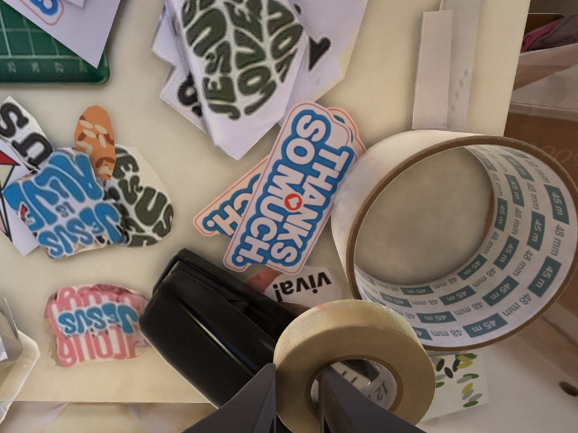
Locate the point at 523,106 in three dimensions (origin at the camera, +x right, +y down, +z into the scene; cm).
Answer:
(17.7, -8.3, 23.6)

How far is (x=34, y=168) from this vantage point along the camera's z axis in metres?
0.144

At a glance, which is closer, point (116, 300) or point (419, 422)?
point (116, 300)

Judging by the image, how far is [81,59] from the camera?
132 mm

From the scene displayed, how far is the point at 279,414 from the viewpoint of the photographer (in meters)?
0.093

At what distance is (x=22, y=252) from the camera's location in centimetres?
16.0

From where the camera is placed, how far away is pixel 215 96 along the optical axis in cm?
13.4

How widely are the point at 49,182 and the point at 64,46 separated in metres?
0.060

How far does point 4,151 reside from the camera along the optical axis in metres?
0.144

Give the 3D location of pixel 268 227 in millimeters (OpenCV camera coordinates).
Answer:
(-10, 5, 152)

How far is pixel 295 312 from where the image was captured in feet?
0.555

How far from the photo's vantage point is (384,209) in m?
0.153

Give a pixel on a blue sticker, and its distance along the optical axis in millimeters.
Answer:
(45, 203), 149 millimeters

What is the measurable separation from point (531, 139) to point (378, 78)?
0.175 m

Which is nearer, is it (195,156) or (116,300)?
(195,156)

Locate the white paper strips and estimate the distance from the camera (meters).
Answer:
[464,62], 0.131 meters

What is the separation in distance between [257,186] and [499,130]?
112mm

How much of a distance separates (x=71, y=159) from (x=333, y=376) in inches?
5.63

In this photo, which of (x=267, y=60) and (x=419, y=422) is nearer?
(x=267, y=60)
